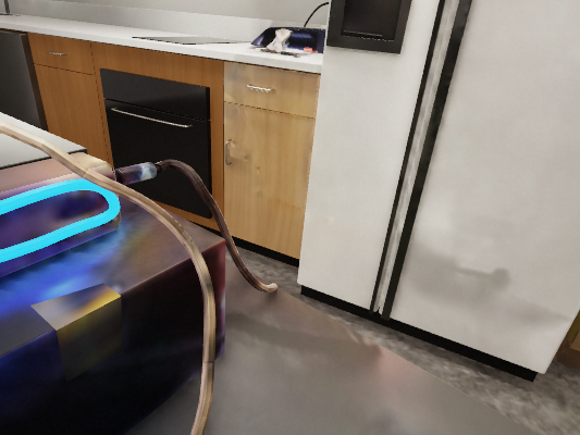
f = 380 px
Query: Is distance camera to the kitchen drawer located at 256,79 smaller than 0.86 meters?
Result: no
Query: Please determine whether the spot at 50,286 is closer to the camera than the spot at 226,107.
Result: yes
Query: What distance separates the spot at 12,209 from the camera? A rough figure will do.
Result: about 0.17 meters
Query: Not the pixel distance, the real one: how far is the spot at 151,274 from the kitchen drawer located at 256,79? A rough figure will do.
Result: about 1.33 meters
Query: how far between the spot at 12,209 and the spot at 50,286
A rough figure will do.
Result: about 0.04 meters
